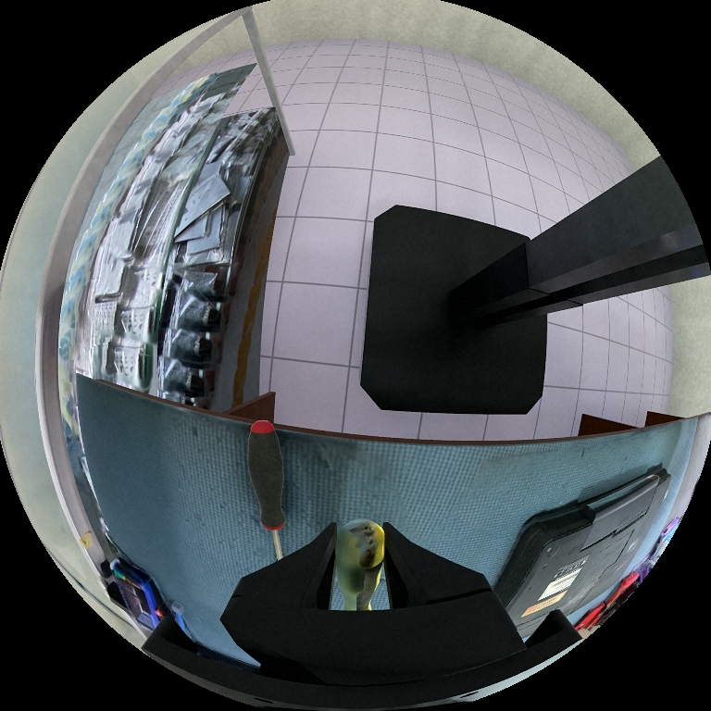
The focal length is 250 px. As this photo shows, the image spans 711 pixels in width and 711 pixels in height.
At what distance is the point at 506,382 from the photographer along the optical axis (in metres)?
0.66

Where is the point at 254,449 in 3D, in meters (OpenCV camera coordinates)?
(-0.061, 0.057, 0.137)

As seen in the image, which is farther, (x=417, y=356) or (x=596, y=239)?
(x=417, y=356)

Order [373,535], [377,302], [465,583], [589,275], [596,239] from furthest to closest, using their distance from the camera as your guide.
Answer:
1. [377,302]
2. [589,275]
3. [596,239]
4. [373,535]
5. [465,583]

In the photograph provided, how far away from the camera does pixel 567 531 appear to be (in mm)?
132

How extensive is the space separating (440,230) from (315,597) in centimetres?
80.2

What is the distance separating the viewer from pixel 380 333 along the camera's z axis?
0.66 m

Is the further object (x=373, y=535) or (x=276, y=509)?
(x=276, y=509)

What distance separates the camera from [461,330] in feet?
2.17

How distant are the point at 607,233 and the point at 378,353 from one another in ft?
1.86

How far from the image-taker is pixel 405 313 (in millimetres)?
661

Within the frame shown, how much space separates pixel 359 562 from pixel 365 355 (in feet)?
1.90

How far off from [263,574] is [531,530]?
23.8 centimetres

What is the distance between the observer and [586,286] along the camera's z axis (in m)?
0.26

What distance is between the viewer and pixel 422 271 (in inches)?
26.02

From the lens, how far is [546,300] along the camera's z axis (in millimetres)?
367

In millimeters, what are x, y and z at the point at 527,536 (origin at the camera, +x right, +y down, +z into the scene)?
(160, 168, 152)

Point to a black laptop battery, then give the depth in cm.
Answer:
(592, 513), 13.5 cm
